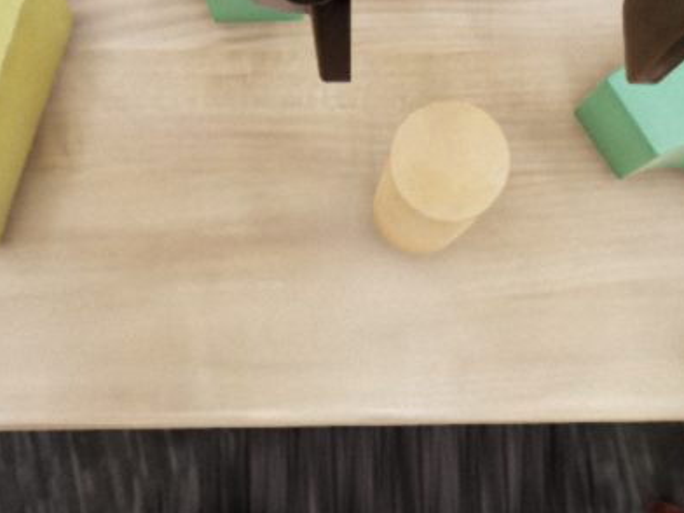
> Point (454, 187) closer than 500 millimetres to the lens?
Yes
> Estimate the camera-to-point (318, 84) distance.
292 millimetres
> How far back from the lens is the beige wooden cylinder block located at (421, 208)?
206 millimetres
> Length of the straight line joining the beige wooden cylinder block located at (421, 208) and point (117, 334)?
145 millimetres
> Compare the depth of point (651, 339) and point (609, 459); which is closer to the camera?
Point (651, 339)
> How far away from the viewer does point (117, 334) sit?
279 millimetres
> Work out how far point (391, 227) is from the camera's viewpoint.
252 millimetres
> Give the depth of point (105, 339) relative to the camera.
279 millimetres
